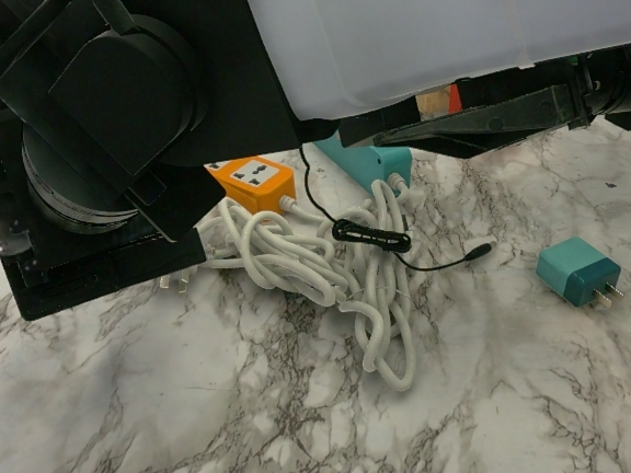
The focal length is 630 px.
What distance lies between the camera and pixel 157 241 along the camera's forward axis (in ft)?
1.162

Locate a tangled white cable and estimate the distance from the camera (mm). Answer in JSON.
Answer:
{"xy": [365, 266], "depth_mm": 471}

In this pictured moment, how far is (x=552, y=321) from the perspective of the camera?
457 millimetres

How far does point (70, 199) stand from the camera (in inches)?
8.59

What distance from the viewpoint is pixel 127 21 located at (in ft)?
0.517

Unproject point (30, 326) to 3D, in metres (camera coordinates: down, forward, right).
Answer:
(0.068, 0.478, -0.216)

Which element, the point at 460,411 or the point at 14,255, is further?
the point at 460,411

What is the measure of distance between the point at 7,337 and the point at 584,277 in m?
0.426

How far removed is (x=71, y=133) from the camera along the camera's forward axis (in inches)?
7.46

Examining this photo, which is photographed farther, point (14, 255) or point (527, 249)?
point (527, 249)

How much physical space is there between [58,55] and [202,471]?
267 mm

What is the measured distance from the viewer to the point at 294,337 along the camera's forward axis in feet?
1.497

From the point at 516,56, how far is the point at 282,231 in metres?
0.382

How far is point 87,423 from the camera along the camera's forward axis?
0.407 meters

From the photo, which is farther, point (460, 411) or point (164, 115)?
point (460, 411)

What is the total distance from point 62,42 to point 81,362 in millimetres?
304

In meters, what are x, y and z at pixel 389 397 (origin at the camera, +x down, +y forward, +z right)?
(0.106, 0.411, 0.048)

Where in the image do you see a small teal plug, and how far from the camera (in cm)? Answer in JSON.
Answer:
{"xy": [574, 281], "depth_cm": 45.4}

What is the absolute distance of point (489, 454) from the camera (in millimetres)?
375
